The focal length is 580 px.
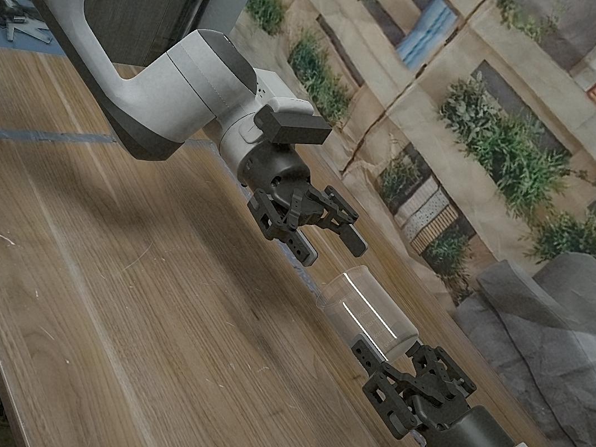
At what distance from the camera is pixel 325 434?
28.03 inches

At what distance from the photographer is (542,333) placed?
951 mm

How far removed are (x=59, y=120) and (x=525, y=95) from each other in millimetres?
723

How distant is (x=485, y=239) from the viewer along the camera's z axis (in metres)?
0.961

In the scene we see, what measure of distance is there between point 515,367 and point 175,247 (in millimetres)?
601

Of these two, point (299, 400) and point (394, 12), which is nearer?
point (299, 400)

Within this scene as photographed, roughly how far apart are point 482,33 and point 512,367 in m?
0.554

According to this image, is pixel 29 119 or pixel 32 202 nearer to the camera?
pixel 32 202

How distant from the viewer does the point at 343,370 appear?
0.807 metres

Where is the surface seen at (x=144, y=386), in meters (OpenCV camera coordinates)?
(-0.168, 0.180, 0.629)

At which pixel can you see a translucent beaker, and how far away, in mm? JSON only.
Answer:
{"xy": [348, 313], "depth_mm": 608}

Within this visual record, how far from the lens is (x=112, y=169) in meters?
0.855

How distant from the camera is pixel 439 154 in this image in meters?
1.025

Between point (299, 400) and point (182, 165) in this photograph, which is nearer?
point (299, 400)

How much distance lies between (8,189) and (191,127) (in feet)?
0.838

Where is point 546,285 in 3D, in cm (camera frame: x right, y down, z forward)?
(38.6, 9.7, 91.0)

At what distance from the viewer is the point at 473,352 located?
100.4 cm

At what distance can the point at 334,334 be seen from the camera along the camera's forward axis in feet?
2.787
